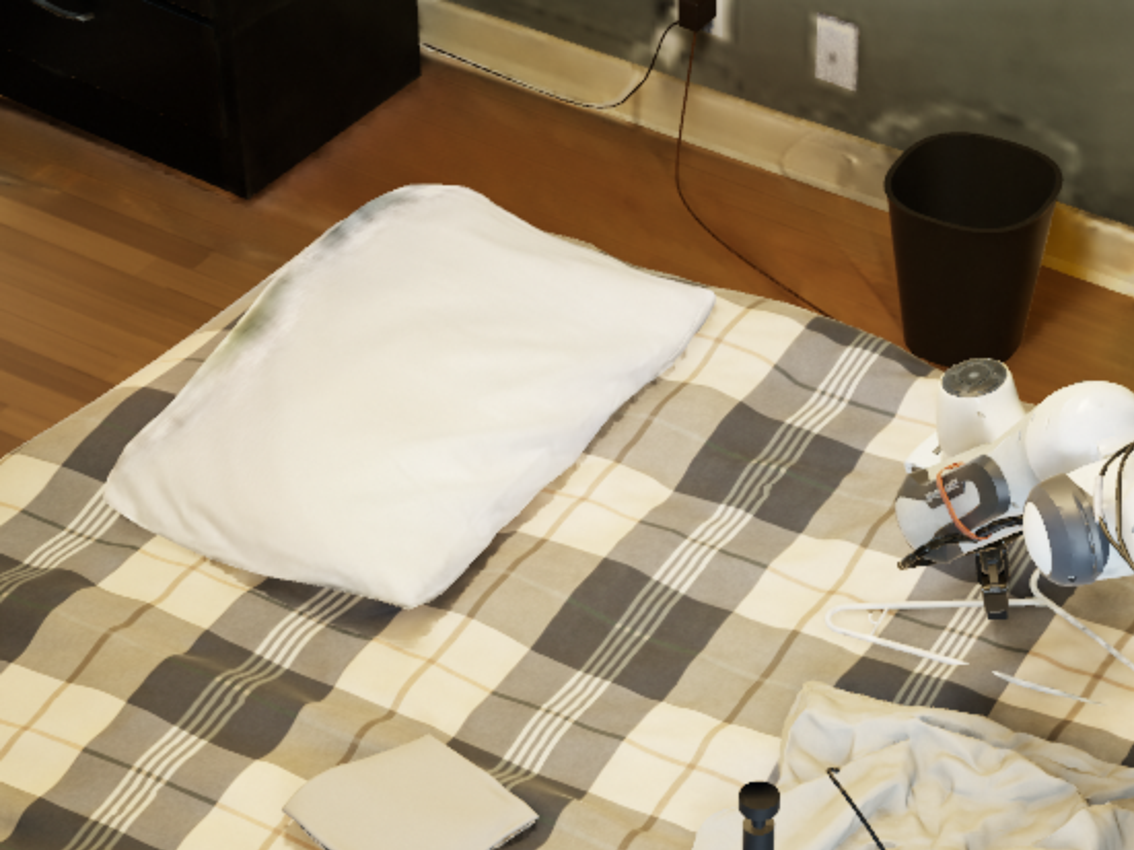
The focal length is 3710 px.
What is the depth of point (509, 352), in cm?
421.0
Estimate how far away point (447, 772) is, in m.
3.801
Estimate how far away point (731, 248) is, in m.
5.630
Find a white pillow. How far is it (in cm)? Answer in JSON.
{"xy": [414, 332], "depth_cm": 422.0}
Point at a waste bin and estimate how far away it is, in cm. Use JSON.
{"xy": [997, 231], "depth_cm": 520.3}
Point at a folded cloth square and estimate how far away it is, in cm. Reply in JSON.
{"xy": [416, 787], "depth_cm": 377.4}
